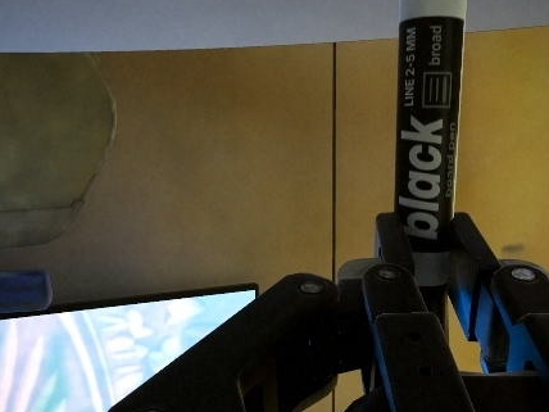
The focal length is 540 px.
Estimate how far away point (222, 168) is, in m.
1.249
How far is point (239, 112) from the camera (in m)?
1.251
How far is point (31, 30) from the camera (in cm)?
25.5
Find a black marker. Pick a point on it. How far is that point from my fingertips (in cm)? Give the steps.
Where the fingertips would meet: pixel (418, 239), depth ≈ 16.7 cm
Black marker: pixel (432, 171), depth ≈ 15.0 cm
Ahead = object depth − fingertip depth = 15.0 − 16.7 = -1.7 cm
Right of the fingertips ≈ 0.0 cm
Down from the fingertips ≈ -1.9 cm
Distance = √(ahead² + right² + down²) = √((-1.7)² + 0.0² + (-1.9)²) = 2.5 cm
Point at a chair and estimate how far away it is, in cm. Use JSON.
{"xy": [62, 120], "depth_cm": 91.2}
